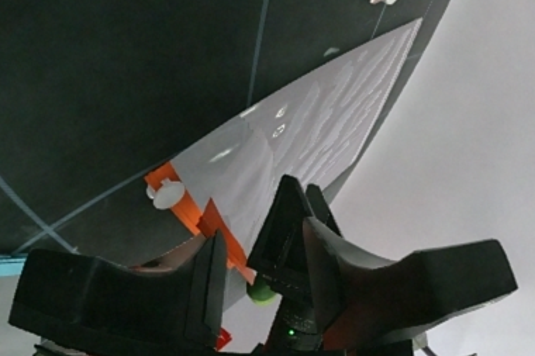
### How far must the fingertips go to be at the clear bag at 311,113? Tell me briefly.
It's 7.6 centimetres.

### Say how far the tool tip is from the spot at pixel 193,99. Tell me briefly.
7.5 centimetres away.

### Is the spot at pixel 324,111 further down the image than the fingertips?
No.

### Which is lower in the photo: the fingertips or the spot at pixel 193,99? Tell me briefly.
The fingertips are lower in the photo.

